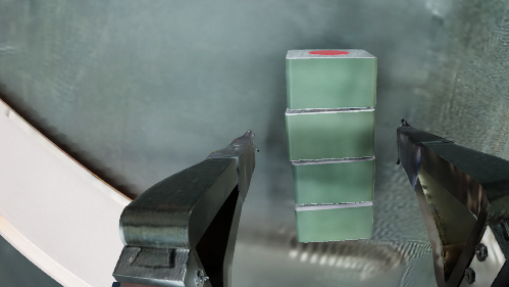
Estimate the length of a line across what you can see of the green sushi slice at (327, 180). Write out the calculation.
Physical size ≈ 3.7 cm
Edge pixels: (292, 183), (374, 178)
Apparent size = √((374 − 292)² + (183 − 178)²) = 82 px
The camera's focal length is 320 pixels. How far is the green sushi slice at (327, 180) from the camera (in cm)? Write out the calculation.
Depth = focal length × physical size / apparent size = 320 × 3.7 / 82 = 14.4 cm
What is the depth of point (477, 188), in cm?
7.7
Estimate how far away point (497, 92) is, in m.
0.164
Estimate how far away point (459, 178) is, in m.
0.088
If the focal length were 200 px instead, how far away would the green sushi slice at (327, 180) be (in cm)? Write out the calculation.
Depth = focal length × physical size / apparent size = 200 × 3.7 / 82 = 9.0 cm
